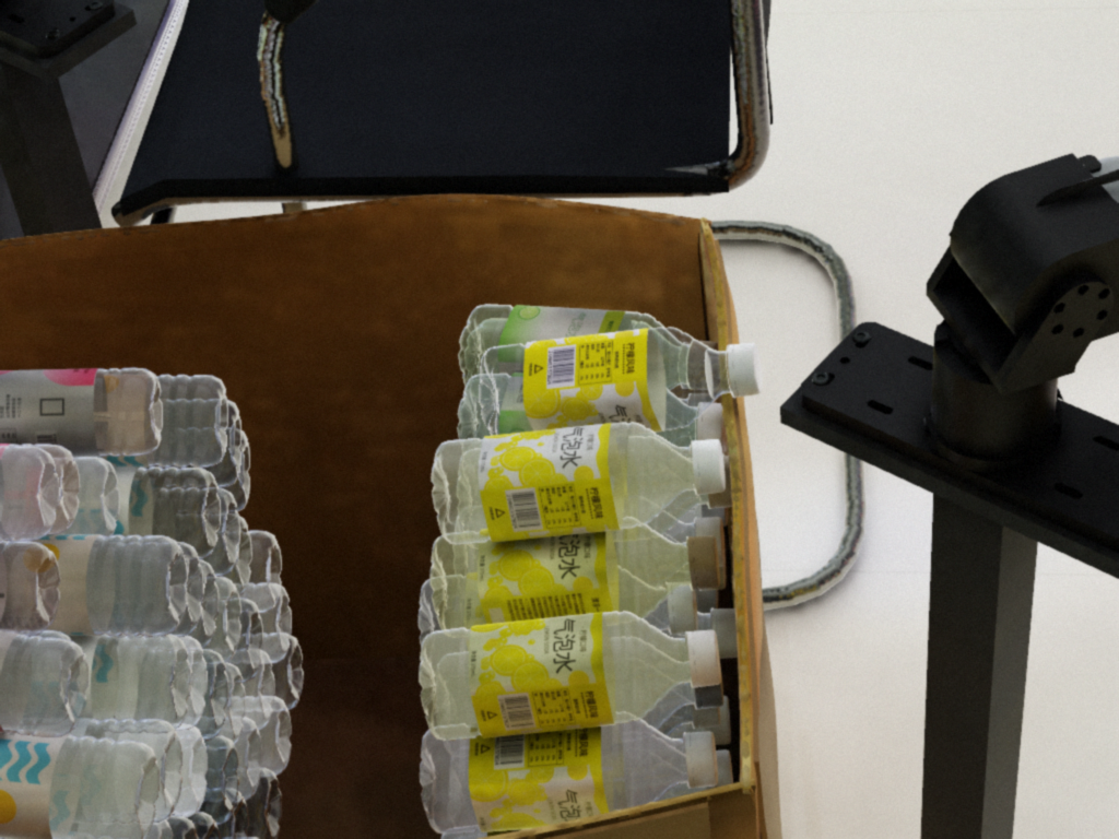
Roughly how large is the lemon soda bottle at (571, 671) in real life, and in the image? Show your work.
True size ~ 15.0 cm
Edge pixels: (422, 687), (689, 659)
Size in pixels = sqrt((689 - 422)**2 + (687 - 659)**2) = 268 px
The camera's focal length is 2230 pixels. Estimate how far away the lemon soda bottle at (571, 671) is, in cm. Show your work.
Distance = focal length * true size / size in pixels = 2230 * 15.0 / 268 = 124.8 cm
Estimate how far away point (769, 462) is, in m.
1.929
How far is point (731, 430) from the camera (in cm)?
132.5
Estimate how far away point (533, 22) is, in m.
1.677
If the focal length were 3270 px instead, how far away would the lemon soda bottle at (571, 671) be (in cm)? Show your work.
Distance = focal length * true size / size in pixels = 3270 * 15.0 / 268 = 183.0 cm
